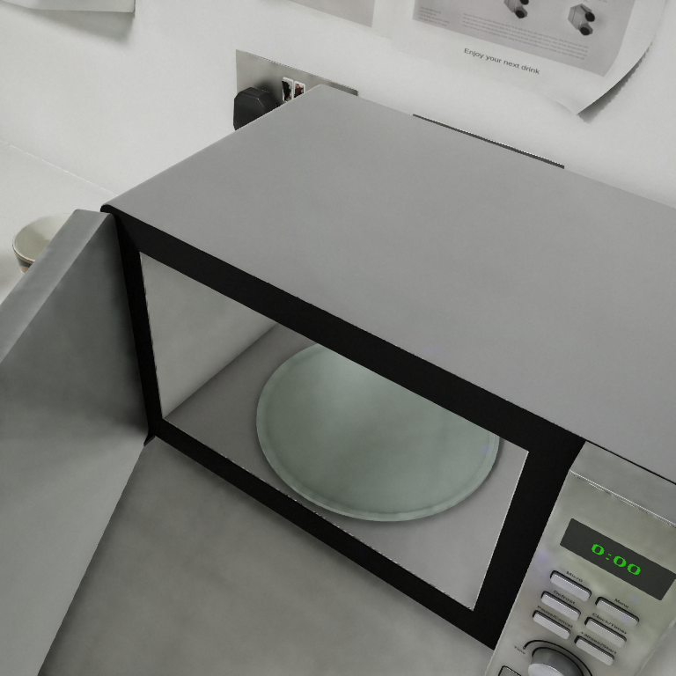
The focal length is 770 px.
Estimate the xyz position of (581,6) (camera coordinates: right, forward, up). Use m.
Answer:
(0.177, 0.562, 0.241)

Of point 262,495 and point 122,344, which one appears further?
point 262,495

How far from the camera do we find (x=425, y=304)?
47.4 cm

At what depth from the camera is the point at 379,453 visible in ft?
2.111

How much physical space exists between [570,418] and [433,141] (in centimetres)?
30.4

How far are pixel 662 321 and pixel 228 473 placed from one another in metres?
0.360

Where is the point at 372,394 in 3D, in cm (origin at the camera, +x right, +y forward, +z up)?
(3.1, 69.3, -5.1)

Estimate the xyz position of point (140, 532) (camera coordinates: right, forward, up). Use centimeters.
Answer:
(-16.3, 63.8, -16.1)

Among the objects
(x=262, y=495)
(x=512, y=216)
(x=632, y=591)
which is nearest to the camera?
(x=632, y=591)

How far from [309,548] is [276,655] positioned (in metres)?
0.093

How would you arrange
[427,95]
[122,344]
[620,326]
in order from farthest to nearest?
[427,95] > [122,344] > [620,326]

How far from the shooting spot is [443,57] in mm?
646

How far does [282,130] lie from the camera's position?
630 millimetres

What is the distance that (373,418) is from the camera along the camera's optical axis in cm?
67.2

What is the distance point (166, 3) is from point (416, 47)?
293 mm

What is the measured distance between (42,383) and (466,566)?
0.327 metres

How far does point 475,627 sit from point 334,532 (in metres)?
0.125

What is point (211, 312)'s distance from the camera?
657mm

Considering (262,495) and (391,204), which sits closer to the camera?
(391,204)

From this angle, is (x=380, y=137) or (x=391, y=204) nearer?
(x=391, y=204)

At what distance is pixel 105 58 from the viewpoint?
88.8cm

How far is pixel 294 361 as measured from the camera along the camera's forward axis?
2.351 feet

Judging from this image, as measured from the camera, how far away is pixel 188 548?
2.064ft
